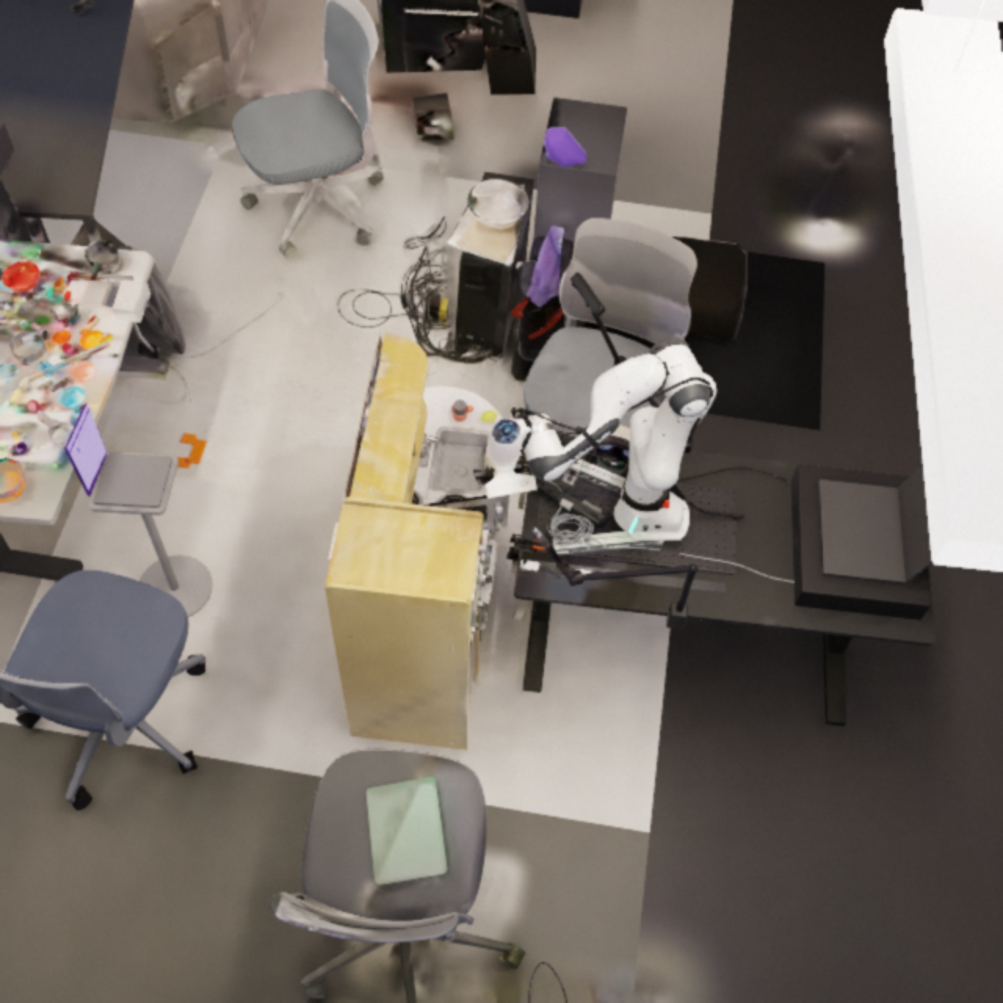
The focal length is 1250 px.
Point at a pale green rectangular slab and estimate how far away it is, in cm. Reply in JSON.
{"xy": [411, 836], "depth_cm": 335.4}
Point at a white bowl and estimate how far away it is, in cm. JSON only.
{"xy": [510, 198], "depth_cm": 470.1}
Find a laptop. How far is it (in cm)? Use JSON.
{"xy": [80, 448], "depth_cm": 369.0}
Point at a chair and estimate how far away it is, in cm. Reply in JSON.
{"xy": [93, 626], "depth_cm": 378.4}
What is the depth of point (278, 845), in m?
3.895
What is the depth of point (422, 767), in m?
3.476
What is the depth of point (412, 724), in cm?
395.7
